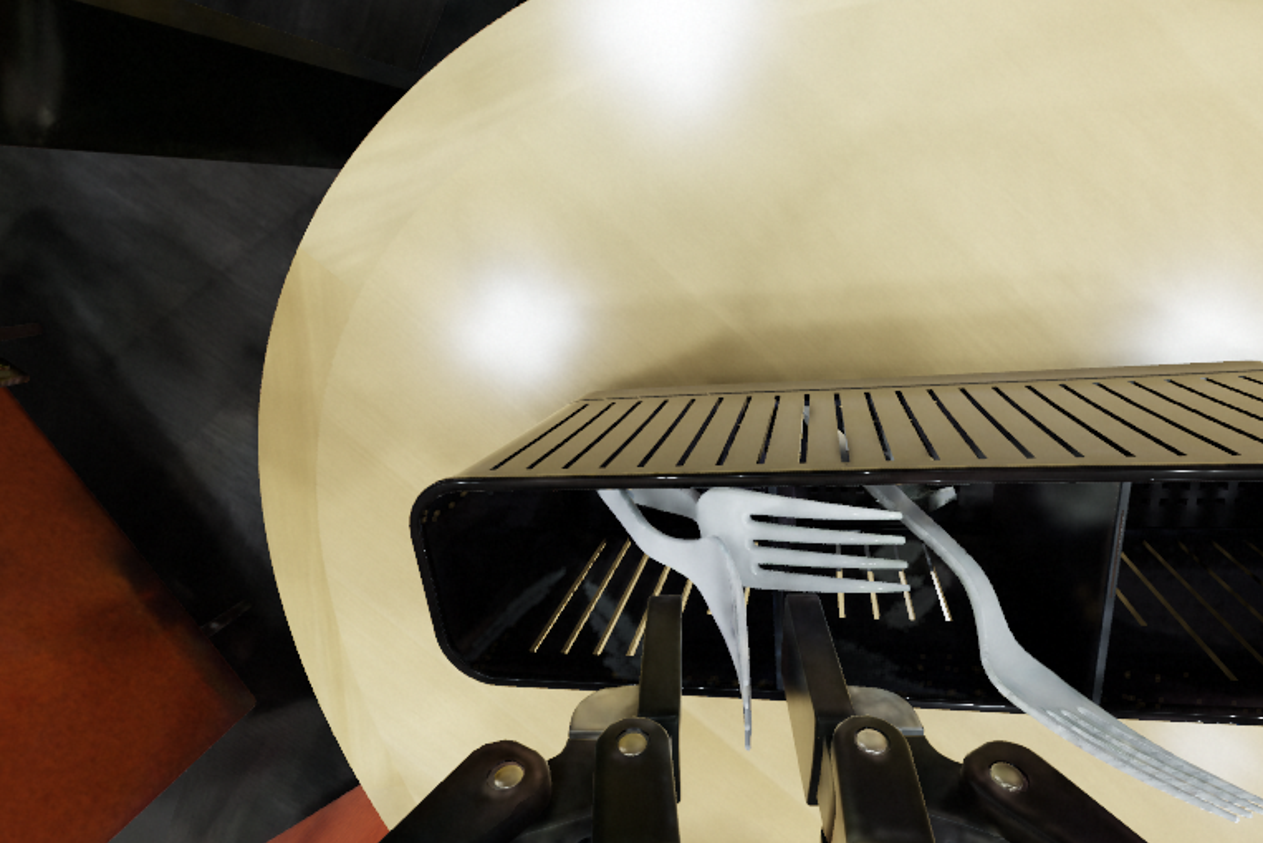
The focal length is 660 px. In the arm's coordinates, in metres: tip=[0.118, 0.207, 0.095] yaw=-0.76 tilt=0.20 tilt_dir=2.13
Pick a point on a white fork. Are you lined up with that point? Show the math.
White fork: pixel (715, 577)
Where the gripper would land: (736, 605)
Error right in the picture: about -0.006 m
Error up in the picture: about 0.002 m
Picture right, in the arm's axes = (cos(yaw), sin(yaw)) = (cos(-0.76), sin(-0.76)) = (0.725, -0.689)
Picture up, in the arm's axes = (-sin(yaw), cos(yaw)) = (0.689, 0.725)
Move = error right * picture right + error up * picture up = -0.006 * (0.725, -0.689) + 0.002 * (0.689, 0.725) = (-0.003, 0.006) m
Target = tip + move = (0.118, 0.207) + (-0.003, 0.006) = (0.115, 0.213) m
Distance to move = sqrt((-0.003)^2 + 0.006^2) = 0.007 m
Lined up (within 0.02 m)? 0.007 < 0.02, so yes
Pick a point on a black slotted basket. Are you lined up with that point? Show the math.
Black slotted basket: pixel (1172, 588)
Where the gripper would land: (736, 605)
Error right in the picture: about 0.123 m
Error up in the picture: about -0.017 m, ignoring height (the point only appears above the landing spot because of the viewpoint)
Picture right, in the arm's axes = (cos(yaw), sin(yaw)) = (cos(-0.76), sin(-0.76)) = (0.725, -0.689)
Picture up, in the arm's axes = (-sin(yaw), cos(yaw)) = (0.689, 0.725)
Move = error right * picture right + error up * picture up = 0.123 * (0.725, -0.689) + (-0.017) * (0.689, 0.725) = (0.077, -0.097) m
Target = tip + move = (0.118, 0.207) + (0.077, -0.097) = (0.195, 0.110) m
Distance to move = sqrt(0.077^2 + (-0.097)^2) = 0.124 m
Lined up (within 0.02 m)? 0.124 >= 0.02, so no
